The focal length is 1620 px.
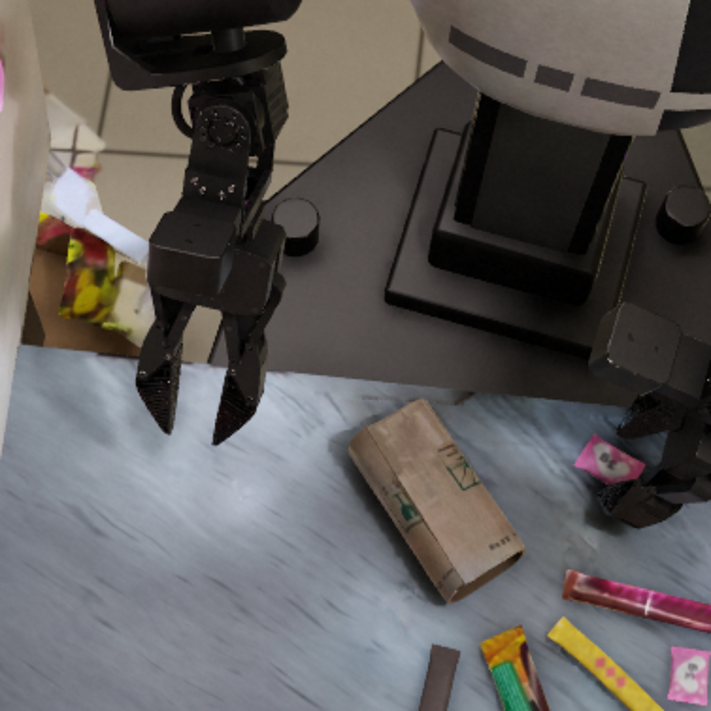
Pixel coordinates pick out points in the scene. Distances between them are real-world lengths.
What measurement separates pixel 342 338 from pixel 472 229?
7.52 inches

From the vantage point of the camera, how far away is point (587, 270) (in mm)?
1706

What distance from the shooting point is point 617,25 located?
903 mm

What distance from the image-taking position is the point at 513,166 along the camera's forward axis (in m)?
1.58

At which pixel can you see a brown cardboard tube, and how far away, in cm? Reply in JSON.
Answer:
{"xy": [461, 527], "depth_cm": 119.6}

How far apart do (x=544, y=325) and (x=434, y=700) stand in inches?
25.74

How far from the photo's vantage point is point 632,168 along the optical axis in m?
1.88

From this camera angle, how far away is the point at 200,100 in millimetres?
1000

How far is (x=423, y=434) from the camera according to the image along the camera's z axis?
122.5 cm

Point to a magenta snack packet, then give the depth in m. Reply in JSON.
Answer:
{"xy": [676, 606], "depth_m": 1.228}

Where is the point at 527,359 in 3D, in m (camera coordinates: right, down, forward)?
(0.187, 0.004, 1.783)

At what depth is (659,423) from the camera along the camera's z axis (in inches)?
48.73

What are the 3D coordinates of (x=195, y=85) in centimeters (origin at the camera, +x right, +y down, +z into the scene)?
(-10.1, -17.1, 102.2)

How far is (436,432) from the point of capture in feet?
4.03

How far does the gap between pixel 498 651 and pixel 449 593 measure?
0.194 feet
